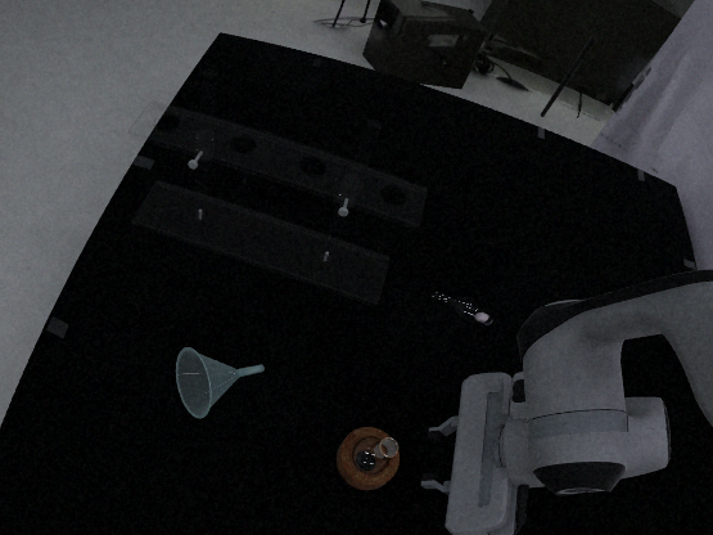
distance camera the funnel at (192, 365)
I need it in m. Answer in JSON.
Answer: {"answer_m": 0.703}
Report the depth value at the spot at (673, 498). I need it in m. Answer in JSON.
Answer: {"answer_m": 0.790}
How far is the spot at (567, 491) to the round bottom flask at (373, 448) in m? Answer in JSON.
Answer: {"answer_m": 0.259}
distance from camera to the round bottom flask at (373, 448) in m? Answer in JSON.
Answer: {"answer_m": 0.654}
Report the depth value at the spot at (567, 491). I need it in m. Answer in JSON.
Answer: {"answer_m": 0.466}
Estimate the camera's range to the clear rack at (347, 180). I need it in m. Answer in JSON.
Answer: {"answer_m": 0.730}
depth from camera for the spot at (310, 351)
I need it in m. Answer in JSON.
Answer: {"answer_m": 0.785}
